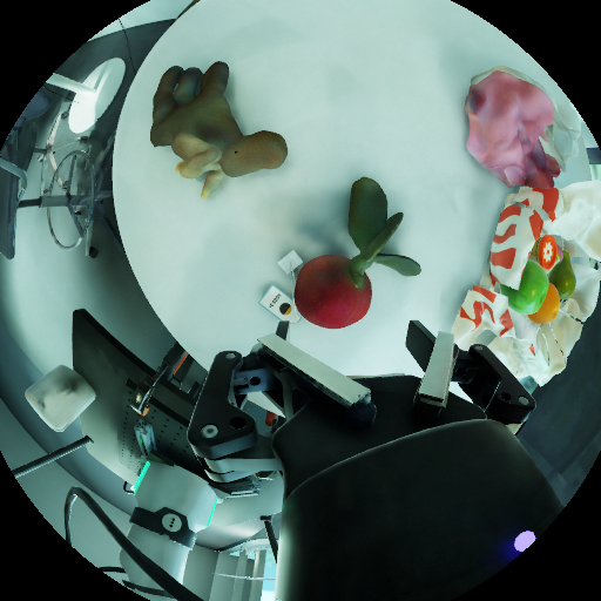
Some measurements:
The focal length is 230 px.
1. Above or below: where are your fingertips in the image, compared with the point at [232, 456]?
above
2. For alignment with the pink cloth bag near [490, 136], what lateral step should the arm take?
19.2 cm to the right
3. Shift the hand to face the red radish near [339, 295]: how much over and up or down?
0.1 cm to the left, 0.9 cm up
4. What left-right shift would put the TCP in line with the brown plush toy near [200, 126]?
13.7 cm to the left
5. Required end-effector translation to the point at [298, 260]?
4.1 cm to the left, 3.1 cm up, 11.0 cm forward
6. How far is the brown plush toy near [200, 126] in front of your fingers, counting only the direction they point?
5.8 cm
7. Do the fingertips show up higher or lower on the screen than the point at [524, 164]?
lower
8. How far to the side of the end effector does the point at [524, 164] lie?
26.0 cm to the right
